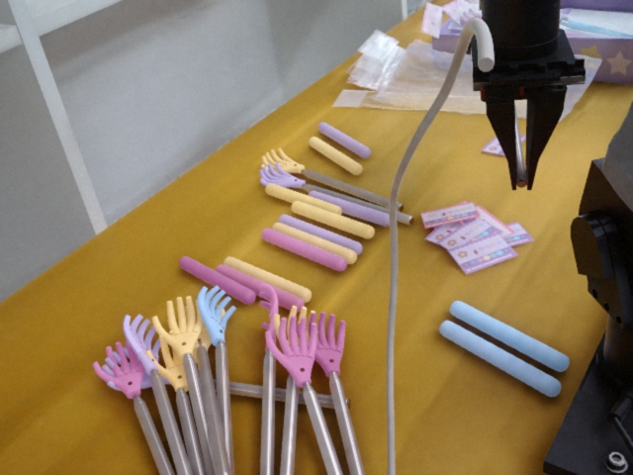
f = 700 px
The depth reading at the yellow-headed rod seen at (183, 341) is 21.9 inches.
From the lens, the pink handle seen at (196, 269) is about 26.1 inches away.
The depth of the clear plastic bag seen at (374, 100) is 35.8 inches.
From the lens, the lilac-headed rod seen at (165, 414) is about 19.9 inches away.
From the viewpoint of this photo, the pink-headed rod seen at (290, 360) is 20.4 inches away.
